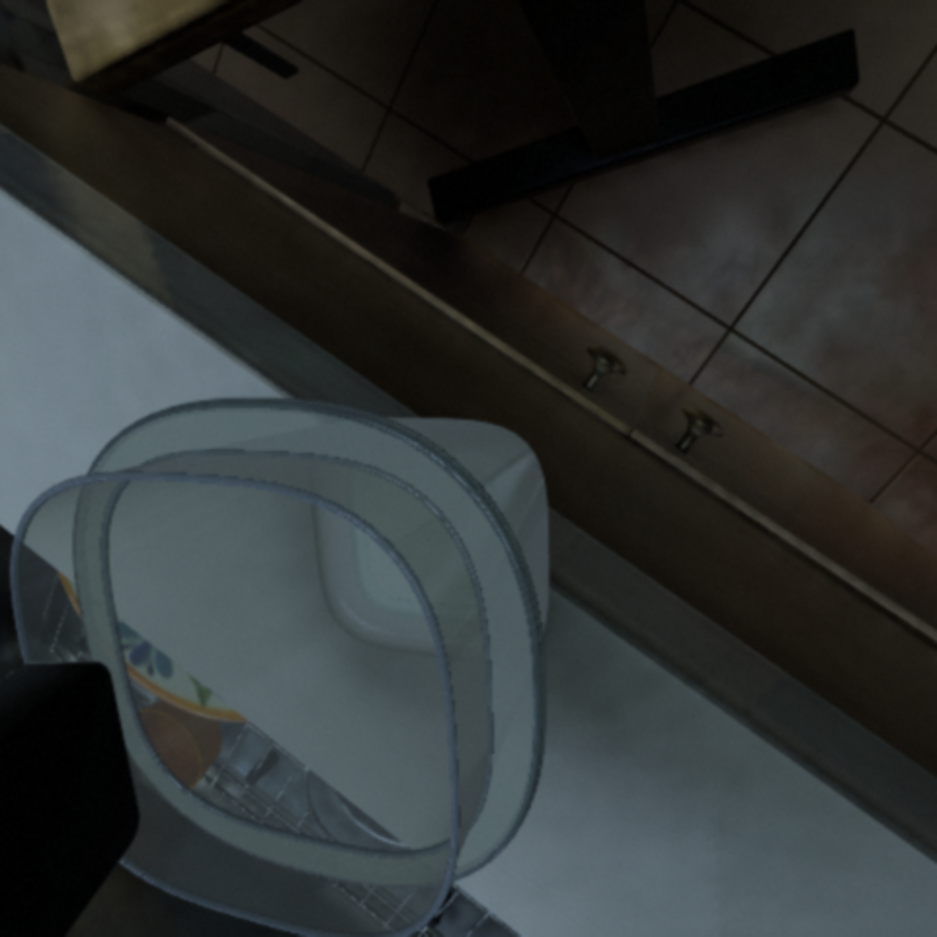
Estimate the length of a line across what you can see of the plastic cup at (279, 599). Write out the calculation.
Real span ≈ 6.9 cm
Edge pixels: (279, 398), (279, 928)
Span in the image = 928 - 398 = 530 px
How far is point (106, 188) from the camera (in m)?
0.232
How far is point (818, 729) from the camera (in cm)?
13.3
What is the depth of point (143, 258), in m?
0.149
